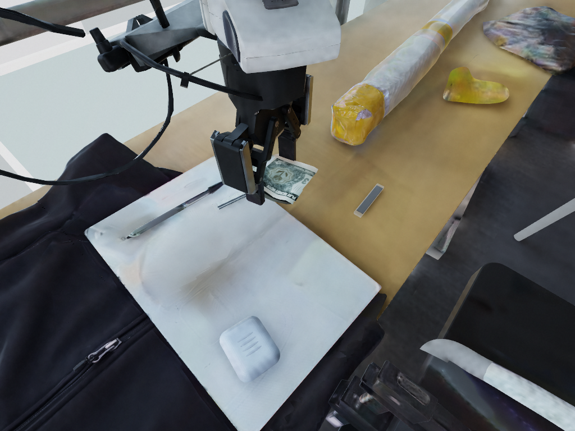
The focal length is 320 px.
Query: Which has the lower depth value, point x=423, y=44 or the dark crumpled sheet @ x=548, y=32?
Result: point x=423, y=44
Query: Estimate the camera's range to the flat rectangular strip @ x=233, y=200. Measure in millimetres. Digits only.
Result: 422
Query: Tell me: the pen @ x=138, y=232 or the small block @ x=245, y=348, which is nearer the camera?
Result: small block
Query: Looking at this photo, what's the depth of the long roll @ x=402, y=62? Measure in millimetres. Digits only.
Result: 571
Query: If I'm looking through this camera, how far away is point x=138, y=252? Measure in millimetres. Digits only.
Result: 372
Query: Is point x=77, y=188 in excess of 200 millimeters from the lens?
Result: yes
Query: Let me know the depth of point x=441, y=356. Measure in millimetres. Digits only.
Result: 222
